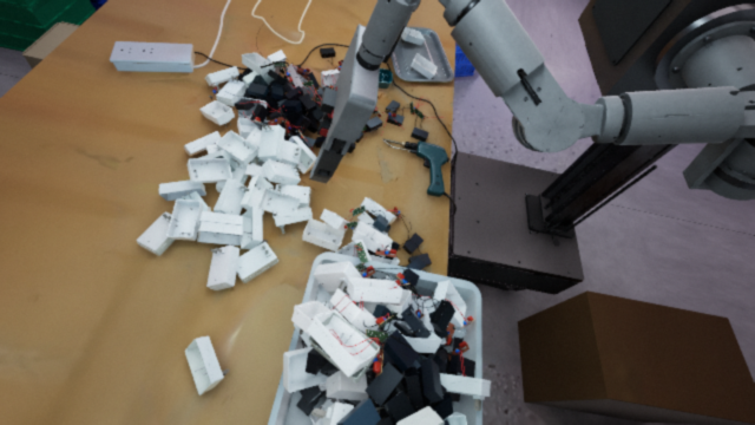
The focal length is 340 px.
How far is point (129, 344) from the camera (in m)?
0.63
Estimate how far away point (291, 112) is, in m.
0.91
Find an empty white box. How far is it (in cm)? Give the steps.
Position in the image: (280, 202)
Edge pixels: (260, 197), (297, 209)
Apparent size = √((297 - 260)² + (209 - 197)²) = 39 px
Actual size ≈ 8.9 cm
Depth = focal length × actual size / apparent size = 340 × 8.9 / 39 = 77.6 cm
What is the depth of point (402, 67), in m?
1.18
